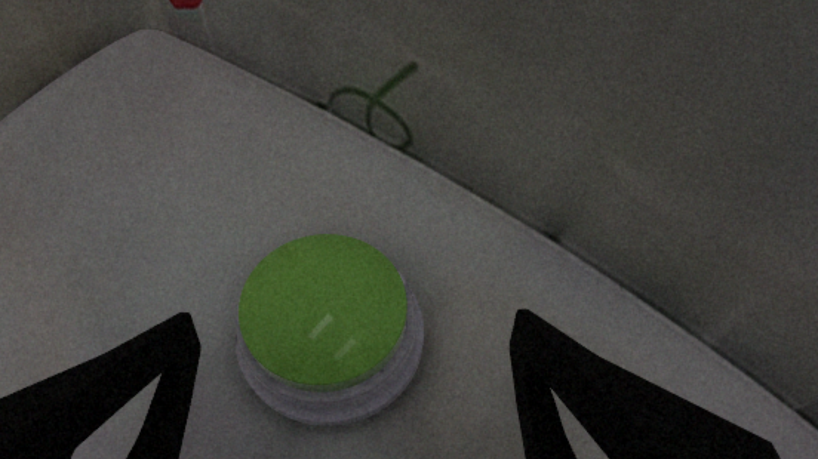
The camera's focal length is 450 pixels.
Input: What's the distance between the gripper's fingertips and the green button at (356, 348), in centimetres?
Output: Distance from the claw tips to the green button at (356, 348) is estimated at 5.0 centimetres.
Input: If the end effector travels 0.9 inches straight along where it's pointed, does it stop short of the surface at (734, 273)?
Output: yes
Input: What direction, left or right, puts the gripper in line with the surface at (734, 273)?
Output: To grasp the surface at (734, 273), the jaws have to slide right.
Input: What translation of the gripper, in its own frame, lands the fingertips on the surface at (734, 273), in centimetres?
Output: In the end effector's own frame, reaching the surface at (734, 273) takes a move of 17.6 centimetres to the right, 1.8 centimetres down and 5.1 centimetres forward.
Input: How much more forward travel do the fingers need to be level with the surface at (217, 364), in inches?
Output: The axial distance from the jaws to the surface at (217, 364) is 2.1 inches.
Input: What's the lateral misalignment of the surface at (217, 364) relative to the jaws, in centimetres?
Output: The lateral move that lines the hand up with the surface at (217, 364) is 7.1 centimetres to the left.
